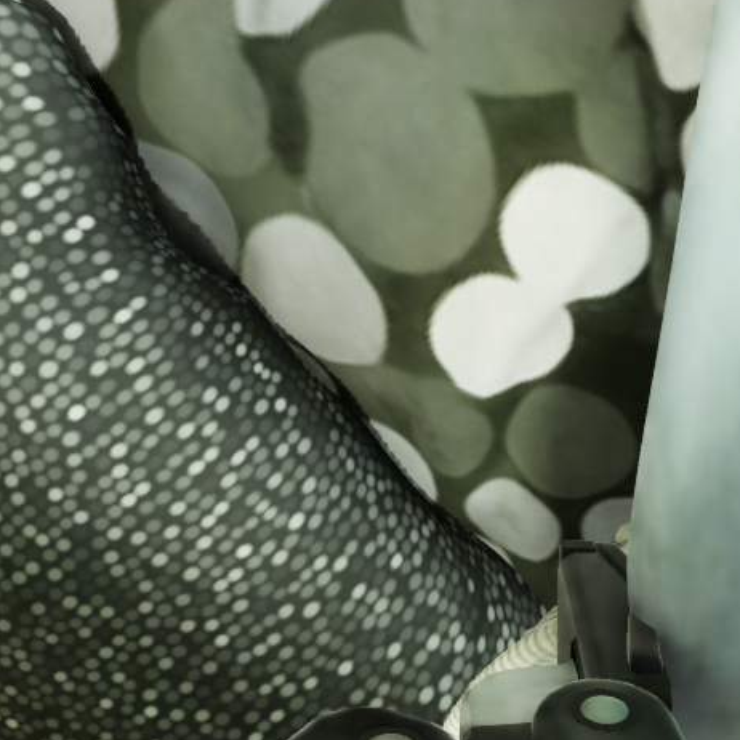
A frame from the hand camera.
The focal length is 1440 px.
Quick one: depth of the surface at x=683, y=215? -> The surface at x=683, y=215 lies at roughly 111 mm from the camera.
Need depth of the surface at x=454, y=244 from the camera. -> The surface at x=454, y=244 has a depth from the camera of 527 mm.
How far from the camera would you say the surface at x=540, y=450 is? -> The distance between the lens and the surface at x=540, y=450 is 580 mm.
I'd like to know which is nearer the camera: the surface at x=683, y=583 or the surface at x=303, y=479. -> Between the surface at x=303, y=479 and the surface at x=683, y=583, the nearer to the camera turns out to be the surface at x=683, y=583.
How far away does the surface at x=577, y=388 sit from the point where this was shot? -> Relative to the camera, the surface at x=577, y=388 sits at a depth of 559 mm.
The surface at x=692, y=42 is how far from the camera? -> The range from the camera to the surface at x=692, y=42 is 470 mm.
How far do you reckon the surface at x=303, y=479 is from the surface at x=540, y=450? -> The surface at x=303, y=479 and the surface at x=540, y=450 are 99 mm apart.
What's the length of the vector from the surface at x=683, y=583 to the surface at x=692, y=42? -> Measured in 3D, the distance from the surface at x=683, y=583 to the surface at x=692, y=42 is 369 mm.
